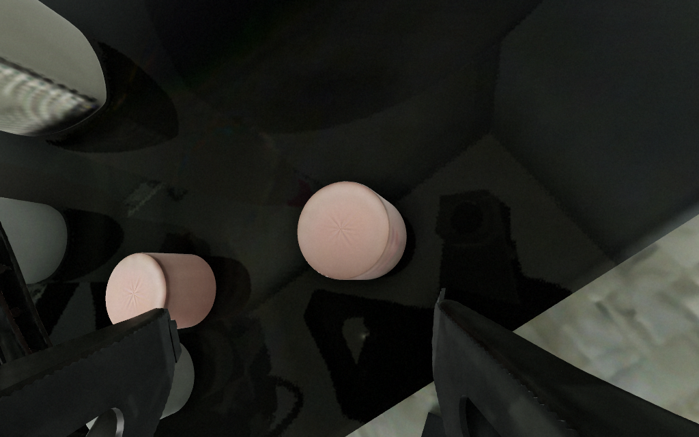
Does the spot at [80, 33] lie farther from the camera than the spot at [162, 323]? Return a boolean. true
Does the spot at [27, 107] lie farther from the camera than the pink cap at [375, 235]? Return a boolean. true
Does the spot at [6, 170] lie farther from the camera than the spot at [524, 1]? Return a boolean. true
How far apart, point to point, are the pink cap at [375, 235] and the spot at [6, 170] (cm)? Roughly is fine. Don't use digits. nineteen centimetres
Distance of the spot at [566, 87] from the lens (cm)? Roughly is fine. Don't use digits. nine centimetres
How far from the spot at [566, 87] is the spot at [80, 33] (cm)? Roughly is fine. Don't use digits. nineteen centimetres
